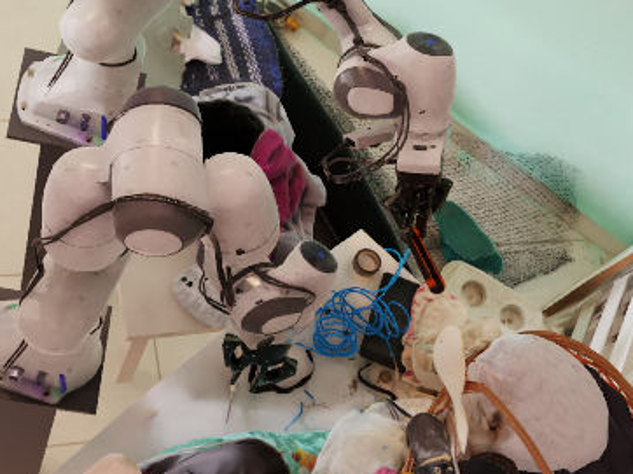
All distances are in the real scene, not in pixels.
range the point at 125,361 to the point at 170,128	1.4 m
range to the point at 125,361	2.7 m
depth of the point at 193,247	2.6 m
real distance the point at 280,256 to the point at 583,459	0.8 m
